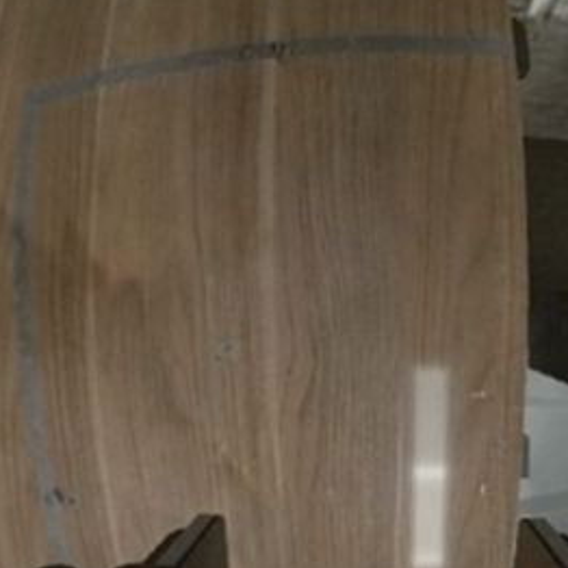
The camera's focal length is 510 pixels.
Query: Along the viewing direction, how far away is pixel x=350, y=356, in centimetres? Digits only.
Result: 41.7
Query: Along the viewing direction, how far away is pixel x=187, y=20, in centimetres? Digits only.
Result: 46.2
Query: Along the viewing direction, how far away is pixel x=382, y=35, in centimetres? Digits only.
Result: 42.6
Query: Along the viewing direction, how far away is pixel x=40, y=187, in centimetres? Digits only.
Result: 48.2
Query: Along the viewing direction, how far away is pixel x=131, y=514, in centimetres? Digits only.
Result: 44.9
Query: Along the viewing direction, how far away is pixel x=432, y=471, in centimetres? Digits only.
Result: 39.9
